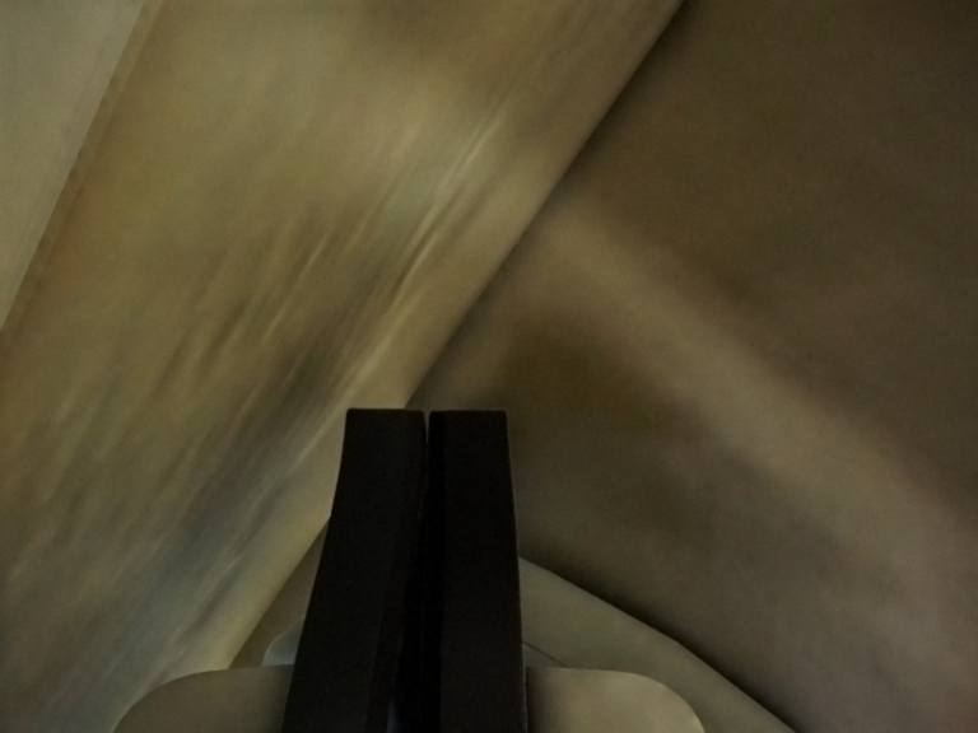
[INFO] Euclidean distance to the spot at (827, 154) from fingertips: 4.7cm.
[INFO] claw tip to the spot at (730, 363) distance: 3.2cm.
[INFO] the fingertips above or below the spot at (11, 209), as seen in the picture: Below.
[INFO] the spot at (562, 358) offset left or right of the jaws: Right 1.3cm.
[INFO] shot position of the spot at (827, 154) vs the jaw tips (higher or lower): Higher.
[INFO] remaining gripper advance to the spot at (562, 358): 2.0cm.
